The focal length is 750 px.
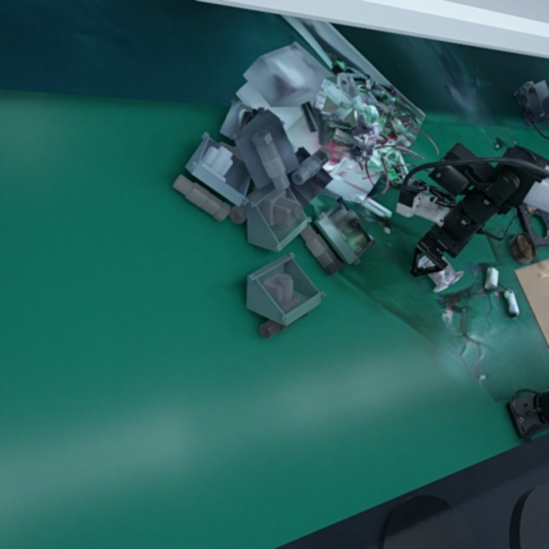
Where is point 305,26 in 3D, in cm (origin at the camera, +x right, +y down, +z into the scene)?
(5.6, -44.7, 134.7)

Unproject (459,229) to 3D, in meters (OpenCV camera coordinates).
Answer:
(0.310, -0.076, 1.258)

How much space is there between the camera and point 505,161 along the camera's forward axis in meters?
1.118

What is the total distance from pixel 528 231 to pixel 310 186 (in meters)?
0.659

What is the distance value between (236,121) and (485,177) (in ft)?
1.329

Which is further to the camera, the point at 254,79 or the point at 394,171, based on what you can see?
the point at 394,171

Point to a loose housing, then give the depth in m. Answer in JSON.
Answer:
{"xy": [278, 302], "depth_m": 1.081}

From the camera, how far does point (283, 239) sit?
1.136m

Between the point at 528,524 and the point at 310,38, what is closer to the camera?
the point at 310,38

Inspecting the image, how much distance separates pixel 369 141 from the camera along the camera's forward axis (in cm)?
127.5

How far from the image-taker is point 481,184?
1.173 metres

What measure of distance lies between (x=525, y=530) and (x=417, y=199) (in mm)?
907

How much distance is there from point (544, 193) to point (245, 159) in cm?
45.9

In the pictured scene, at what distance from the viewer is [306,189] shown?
3.917 feet

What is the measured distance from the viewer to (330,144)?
128.6cm

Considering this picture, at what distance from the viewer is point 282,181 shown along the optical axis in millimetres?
1107

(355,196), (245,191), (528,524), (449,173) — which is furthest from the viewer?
(528,524)

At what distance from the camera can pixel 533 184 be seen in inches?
45.04
